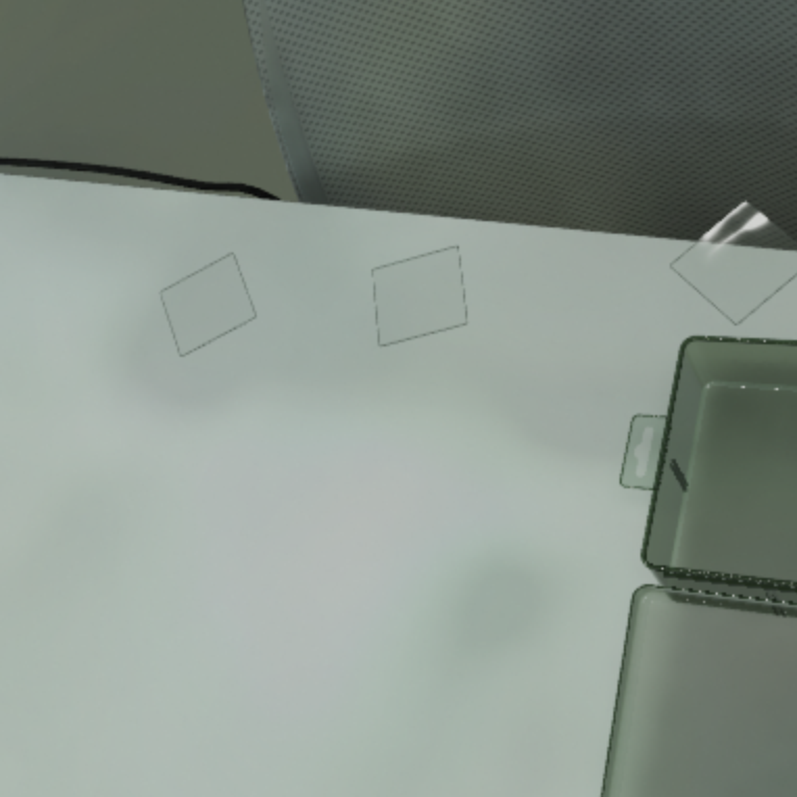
A grasp on the square clear divider at pixel [754, 253] requires a jaw opening of about 5.1 cm.
Along the camera's viewing axis, the square clear divider at pixel [754, 253] is 81.5 cm out.
